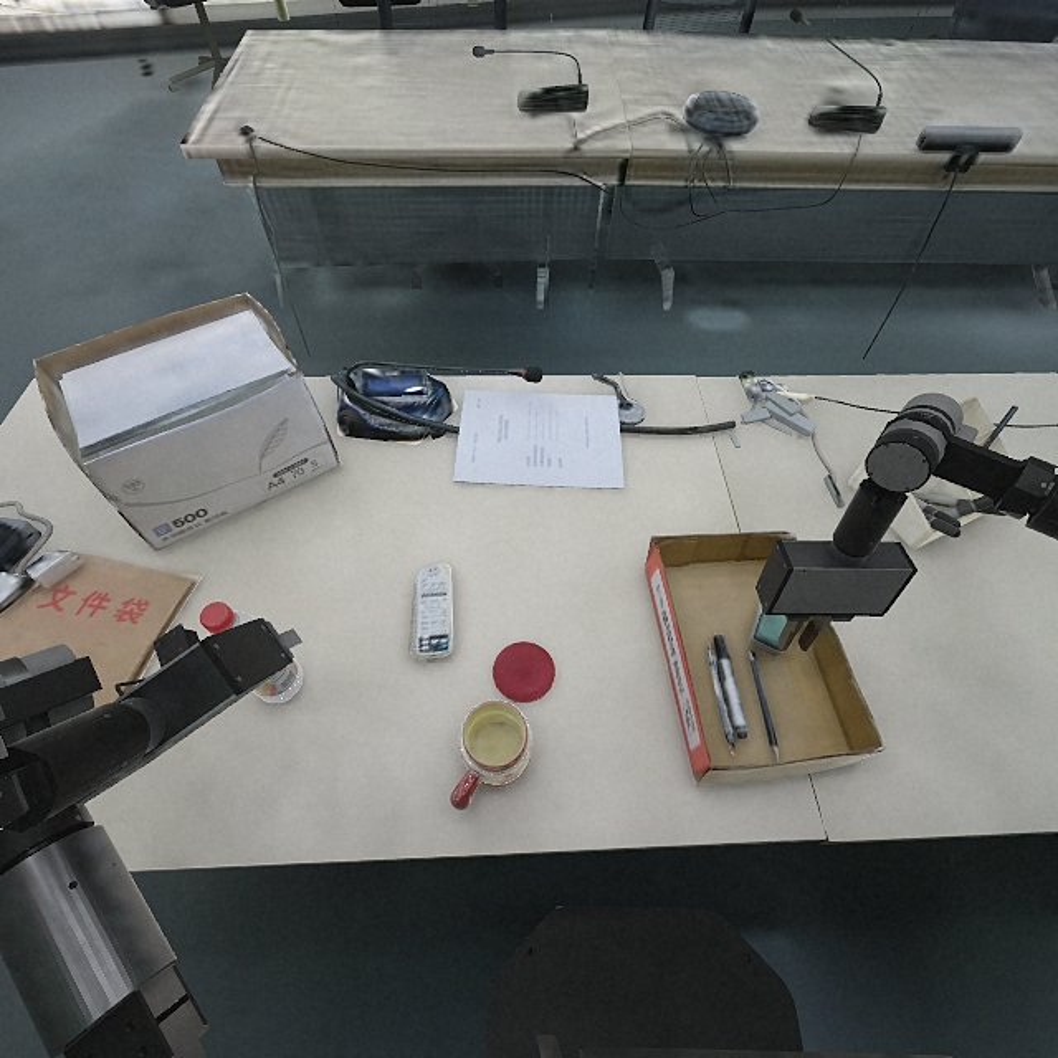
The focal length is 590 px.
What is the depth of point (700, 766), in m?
0.751
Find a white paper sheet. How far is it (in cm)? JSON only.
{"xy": [514, 448], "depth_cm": 105.8}
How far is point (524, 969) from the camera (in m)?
1.016
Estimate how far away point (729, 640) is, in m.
0.880
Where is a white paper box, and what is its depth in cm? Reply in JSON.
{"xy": [113, 374], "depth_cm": 87.4}
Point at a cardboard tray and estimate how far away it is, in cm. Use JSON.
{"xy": [701, 576], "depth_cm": 93.9}
